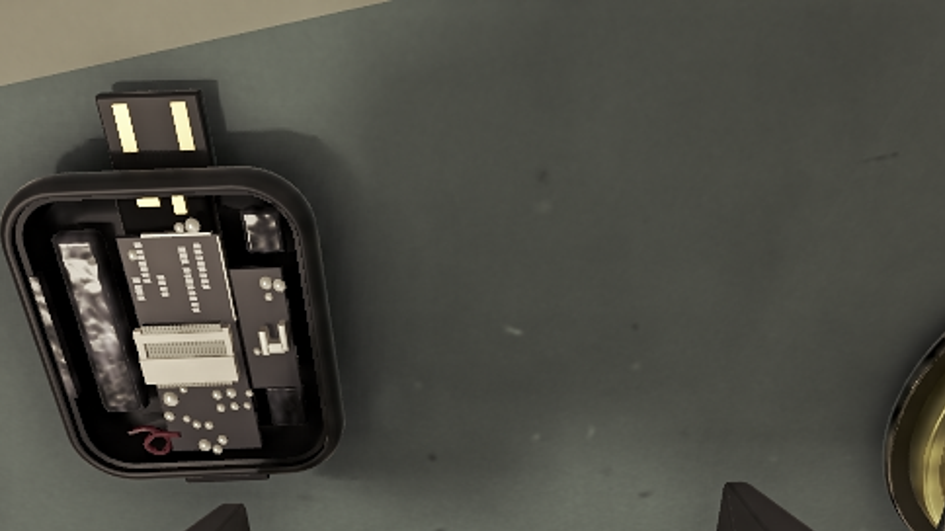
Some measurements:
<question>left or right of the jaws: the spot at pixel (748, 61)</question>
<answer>Right.</answer>
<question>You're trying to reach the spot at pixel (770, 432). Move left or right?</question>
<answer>Right.</answer>
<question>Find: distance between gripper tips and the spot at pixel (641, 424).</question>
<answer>3.0cm.</answer>
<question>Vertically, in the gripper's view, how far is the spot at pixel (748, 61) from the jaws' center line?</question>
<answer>5.8cm up.</answer>
